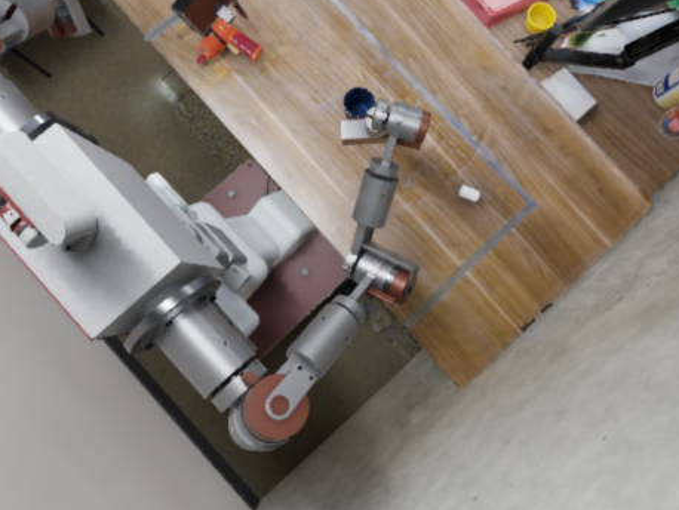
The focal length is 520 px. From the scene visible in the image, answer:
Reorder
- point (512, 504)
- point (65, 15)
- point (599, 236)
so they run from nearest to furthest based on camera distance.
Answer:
1. point (512, 504)
2. point (65, 15)
3. point (599, 236)

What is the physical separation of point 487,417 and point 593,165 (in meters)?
0.768

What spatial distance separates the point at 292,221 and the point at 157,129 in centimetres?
91.3

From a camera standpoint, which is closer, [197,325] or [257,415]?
[257,415]

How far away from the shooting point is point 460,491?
0.904m

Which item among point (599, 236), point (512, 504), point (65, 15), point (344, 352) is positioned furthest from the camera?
point (344, 352)

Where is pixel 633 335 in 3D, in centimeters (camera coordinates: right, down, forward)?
(51.3, 14.0, 87.0)

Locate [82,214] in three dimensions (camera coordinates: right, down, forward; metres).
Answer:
(-0.296, -0.049, 0.628)

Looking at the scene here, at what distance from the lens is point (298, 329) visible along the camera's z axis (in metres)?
2.237

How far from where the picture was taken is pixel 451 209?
138.1 centimetres

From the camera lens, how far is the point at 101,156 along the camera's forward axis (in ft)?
2.909

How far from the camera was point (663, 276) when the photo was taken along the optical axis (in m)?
0.970

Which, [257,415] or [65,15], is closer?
[257,415]

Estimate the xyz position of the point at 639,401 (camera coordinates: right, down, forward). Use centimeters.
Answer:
(42.2, 20.4, 70.5)

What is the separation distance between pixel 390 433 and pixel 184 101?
165.9 centimetres

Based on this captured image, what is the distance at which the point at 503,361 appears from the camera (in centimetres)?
129.2

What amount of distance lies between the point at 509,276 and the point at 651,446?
2.544 feet

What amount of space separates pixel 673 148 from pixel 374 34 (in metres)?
0.949

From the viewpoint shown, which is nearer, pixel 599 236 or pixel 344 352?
pixel 599 236

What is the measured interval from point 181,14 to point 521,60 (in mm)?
956

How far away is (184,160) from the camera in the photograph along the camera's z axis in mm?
2305

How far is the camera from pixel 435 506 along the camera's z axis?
933 mm

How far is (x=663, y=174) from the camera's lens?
1456 mm
